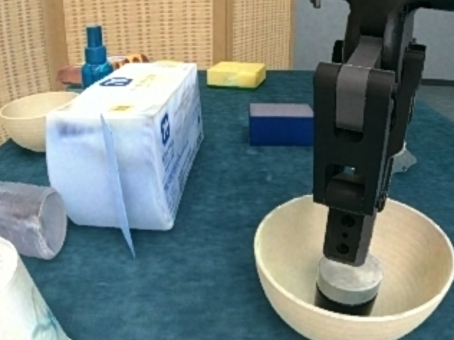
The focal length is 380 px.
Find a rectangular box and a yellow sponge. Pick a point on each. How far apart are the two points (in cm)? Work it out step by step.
Rectangular box: at (278, 125), depth ~ 47.2 cm
Yellow sponge: at (237, 73), depth ~ 72.3 cm
Offset in the image plane ~ 12.2 cm
Depth offset = 72.3 - 47.2 = 25.1 cm
Straight-line distance = sqrt(offset in the image plane**2 + depth offset**2) = sqrt(12.2**2 + 25.1**2) = 27.9 cm
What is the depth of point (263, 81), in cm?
79.0
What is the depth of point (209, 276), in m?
0.259
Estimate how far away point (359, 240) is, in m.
0.163
